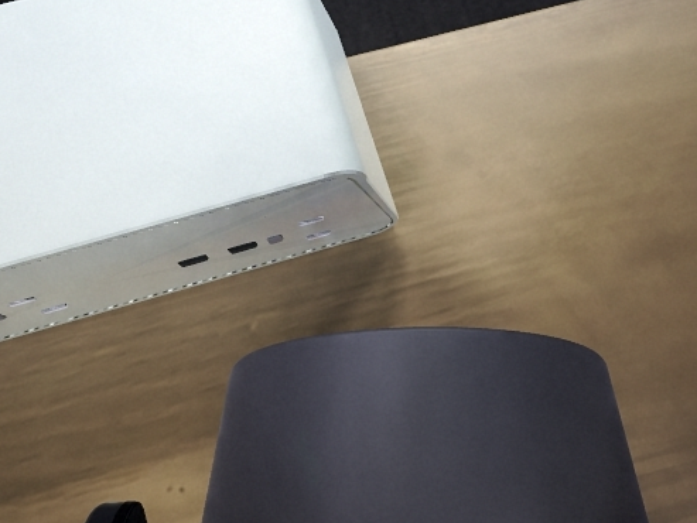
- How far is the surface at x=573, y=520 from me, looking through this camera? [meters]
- 0.092 m
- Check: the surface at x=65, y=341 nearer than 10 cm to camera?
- No
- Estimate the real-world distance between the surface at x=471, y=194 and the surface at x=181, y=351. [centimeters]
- 10.8 cm
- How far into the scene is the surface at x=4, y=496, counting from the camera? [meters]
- 0.183 m
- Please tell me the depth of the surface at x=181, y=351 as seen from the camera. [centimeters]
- 19.2 cm
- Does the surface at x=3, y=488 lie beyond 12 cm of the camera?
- Yes
